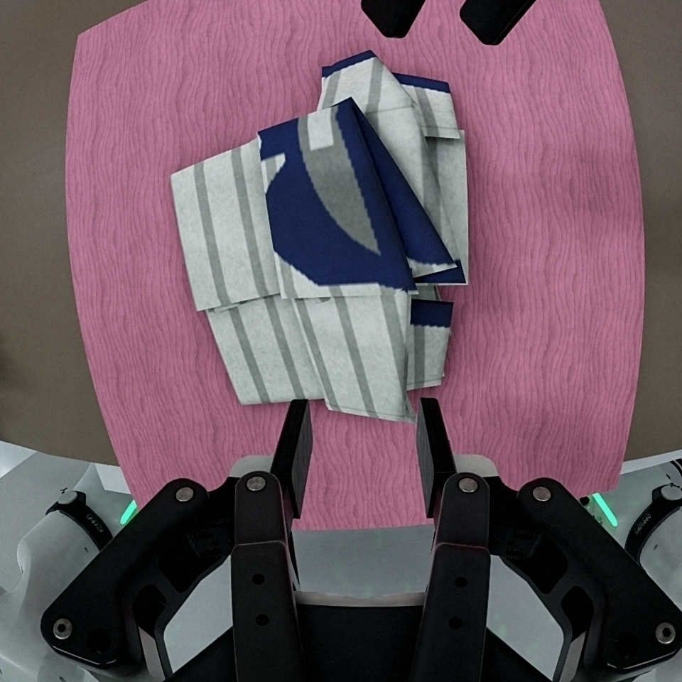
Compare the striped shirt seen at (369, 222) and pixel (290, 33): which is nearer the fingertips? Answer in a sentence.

The striped shirt is closer.

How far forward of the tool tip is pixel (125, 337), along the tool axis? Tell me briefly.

10.8 cm along the approach axis.

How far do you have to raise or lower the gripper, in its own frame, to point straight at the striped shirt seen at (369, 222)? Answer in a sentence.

Move the gripper 6.2 cm up.

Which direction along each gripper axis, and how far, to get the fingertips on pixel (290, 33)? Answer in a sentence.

You'd move 5.1 cm left, 18.6 cm up and 15.1 cm forward.

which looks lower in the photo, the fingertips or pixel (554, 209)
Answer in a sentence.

In the photo, the fingertips appear lower than pixel (554, 209).

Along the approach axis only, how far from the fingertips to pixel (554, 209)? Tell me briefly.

Roughly 12.2 cm ahead of the tips.

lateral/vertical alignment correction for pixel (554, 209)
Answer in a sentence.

You'd go 12.2 cm right and 6.7 cm up.

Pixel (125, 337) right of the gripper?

nope

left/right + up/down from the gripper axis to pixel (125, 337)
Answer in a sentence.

To center pixel (125, 337) on the tool axis, the gripper moves 18.0 cm left and 1.9 cm down.

